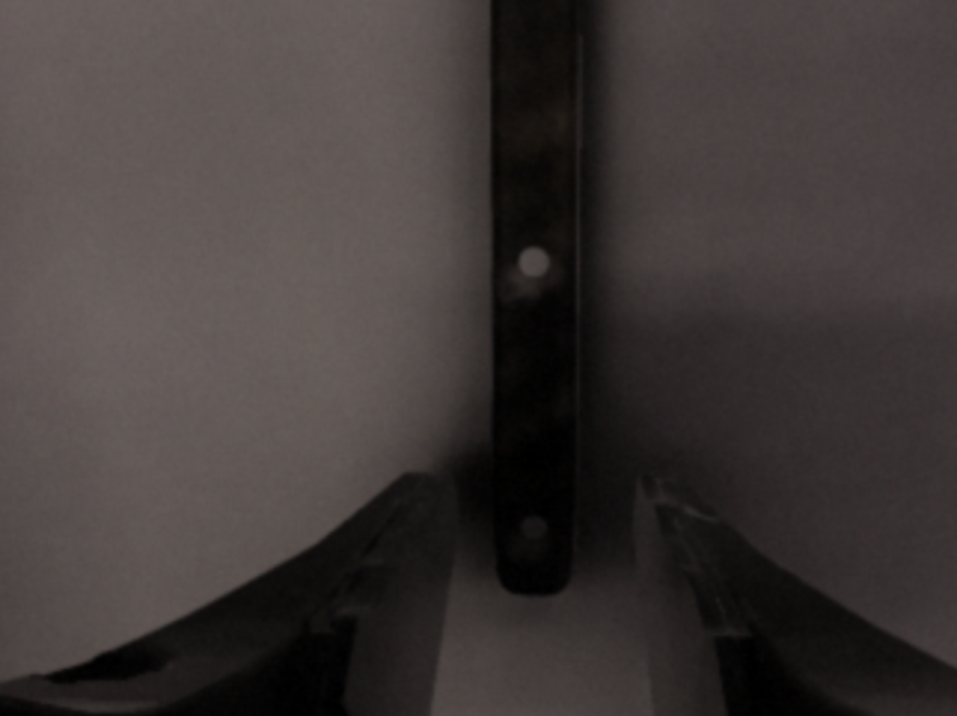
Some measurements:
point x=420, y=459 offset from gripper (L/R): 0.9 inches left
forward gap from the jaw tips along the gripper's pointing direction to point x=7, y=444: 0.3 inches
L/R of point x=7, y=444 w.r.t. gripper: left
